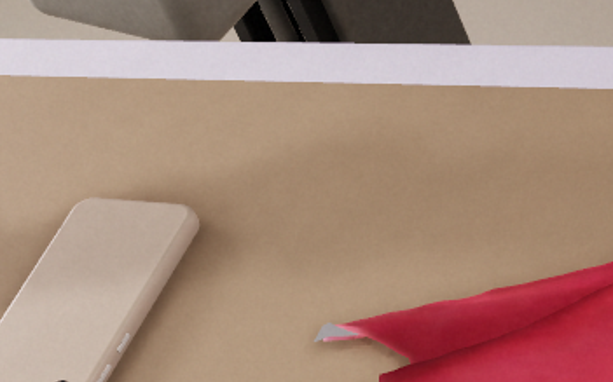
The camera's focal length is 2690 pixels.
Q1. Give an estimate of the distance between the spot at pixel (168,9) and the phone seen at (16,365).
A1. 0.33 meters

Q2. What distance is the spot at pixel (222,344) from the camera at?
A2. 1.33 meters

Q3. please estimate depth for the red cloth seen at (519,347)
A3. 1.22 meters

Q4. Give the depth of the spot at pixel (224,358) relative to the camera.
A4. 1.32 meters

